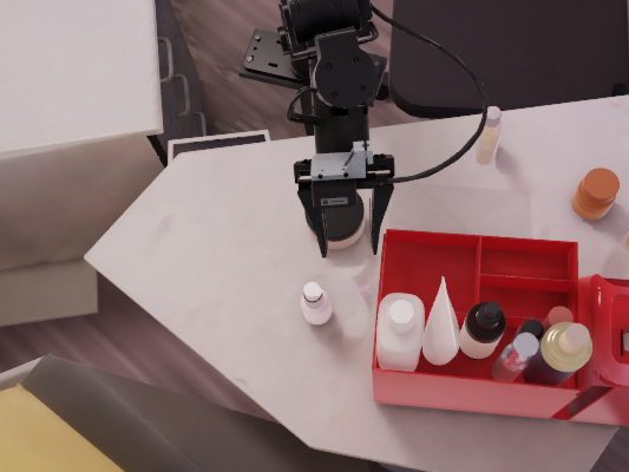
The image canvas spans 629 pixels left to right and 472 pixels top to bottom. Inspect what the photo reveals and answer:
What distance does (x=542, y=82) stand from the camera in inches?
61.50

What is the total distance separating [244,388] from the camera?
3.660 feet

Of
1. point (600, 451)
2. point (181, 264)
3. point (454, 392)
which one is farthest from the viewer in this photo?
point (181, 264)

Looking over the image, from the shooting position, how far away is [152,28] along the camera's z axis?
1531mm

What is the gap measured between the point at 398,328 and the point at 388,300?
0.04 metres

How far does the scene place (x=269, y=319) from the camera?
3.759 ft

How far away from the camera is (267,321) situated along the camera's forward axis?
3.756ft

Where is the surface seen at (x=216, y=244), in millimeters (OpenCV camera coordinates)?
(-138, 13, 1189)

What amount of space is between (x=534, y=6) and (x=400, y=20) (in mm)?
256

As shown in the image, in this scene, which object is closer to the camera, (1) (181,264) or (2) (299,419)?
(2) (299,419)

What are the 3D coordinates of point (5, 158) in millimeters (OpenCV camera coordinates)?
(-548, -137, 1492)

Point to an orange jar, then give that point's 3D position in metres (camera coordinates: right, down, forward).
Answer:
[583, 211], at (0.364, -0.033, 1.141)

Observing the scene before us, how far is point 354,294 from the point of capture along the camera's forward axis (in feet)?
3.77

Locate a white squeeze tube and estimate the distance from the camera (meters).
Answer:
(441, 319), 0.841 meters

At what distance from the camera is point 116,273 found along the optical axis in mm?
1186

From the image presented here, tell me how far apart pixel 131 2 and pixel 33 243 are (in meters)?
0.62

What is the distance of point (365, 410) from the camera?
43.07 inches

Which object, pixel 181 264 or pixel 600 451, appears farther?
pixel 181 264

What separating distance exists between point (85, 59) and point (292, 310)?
67.9 cm
